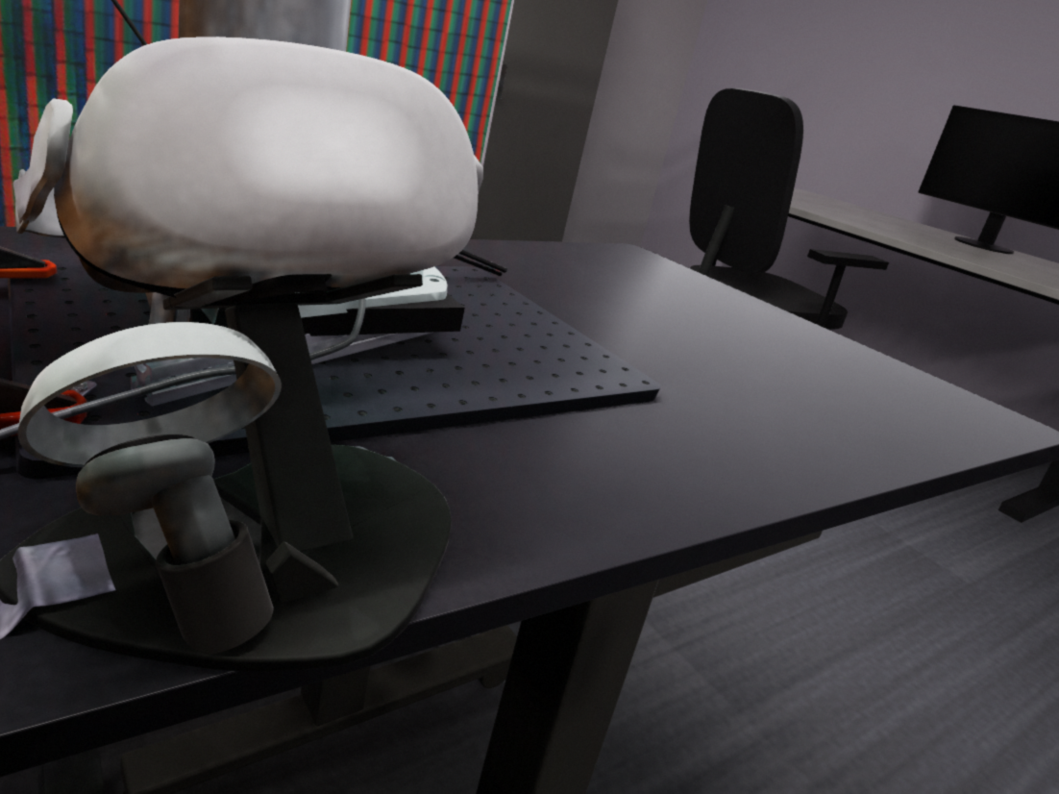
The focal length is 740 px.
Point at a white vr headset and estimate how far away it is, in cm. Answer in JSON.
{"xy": [344, 172], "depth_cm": 27.6}
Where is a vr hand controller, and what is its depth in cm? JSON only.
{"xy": [112, 482], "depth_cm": 26.3}
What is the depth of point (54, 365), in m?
0.244
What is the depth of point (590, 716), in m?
0.655
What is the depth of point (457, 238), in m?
0.318
